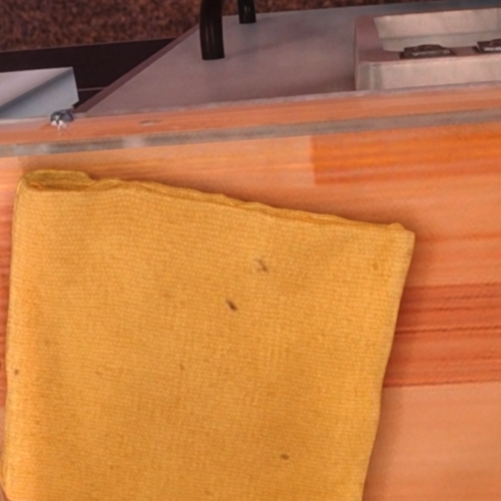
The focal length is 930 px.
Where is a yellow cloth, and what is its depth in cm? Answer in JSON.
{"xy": [135, 344], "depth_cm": 25.0}
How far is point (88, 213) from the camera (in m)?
0.236
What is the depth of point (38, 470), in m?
0.265
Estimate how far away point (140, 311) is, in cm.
24.6
